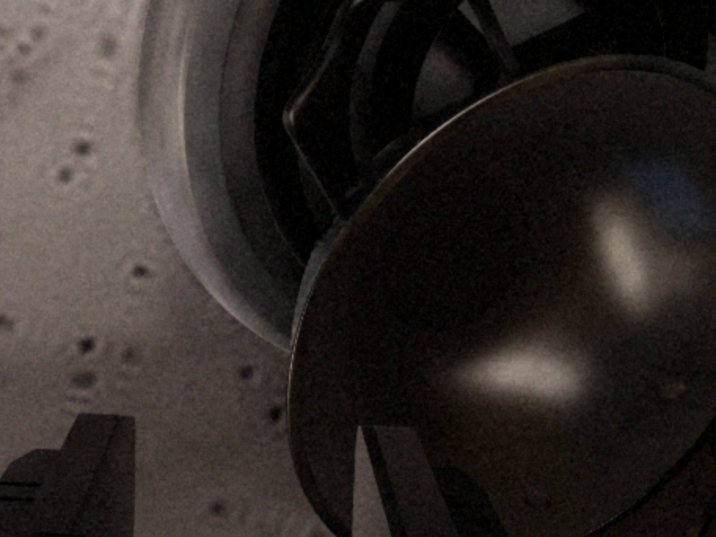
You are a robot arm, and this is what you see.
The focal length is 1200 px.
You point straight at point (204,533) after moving 1.0 cm to the left and 5.0 cm down.
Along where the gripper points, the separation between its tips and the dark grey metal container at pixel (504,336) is 9.2 cm.
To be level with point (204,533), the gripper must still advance 10.3 cm.
